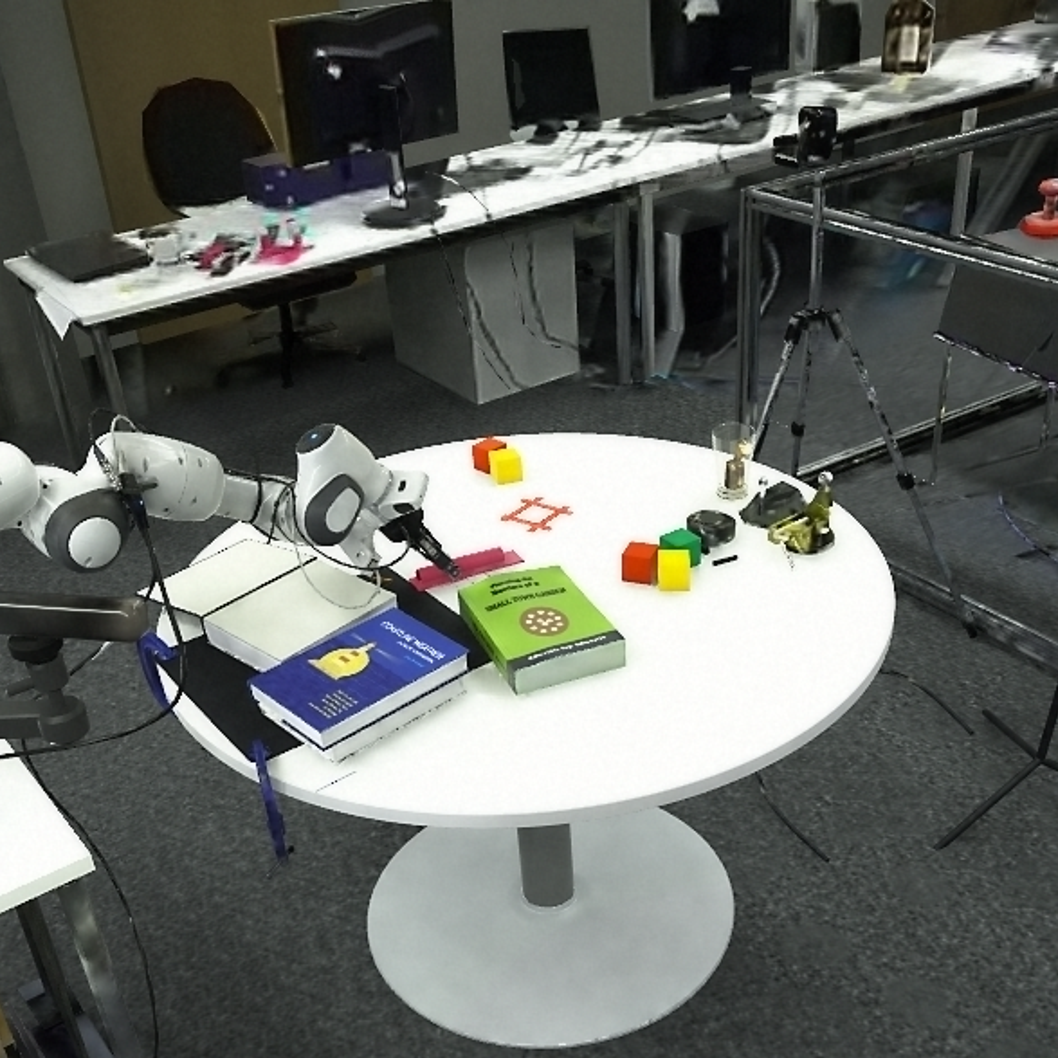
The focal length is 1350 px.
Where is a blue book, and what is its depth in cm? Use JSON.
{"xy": [323, 705], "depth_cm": 183.4}
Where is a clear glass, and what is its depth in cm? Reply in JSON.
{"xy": [730, 437], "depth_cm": 242.0}
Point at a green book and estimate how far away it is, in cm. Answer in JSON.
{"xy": [574, 642], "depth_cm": 197.3}
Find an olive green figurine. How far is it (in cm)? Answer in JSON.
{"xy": [802, 532], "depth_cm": 223.4}
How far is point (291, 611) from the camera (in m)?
2.105
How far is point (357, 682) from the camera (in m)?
1.874
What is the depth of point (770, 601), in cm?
212.7
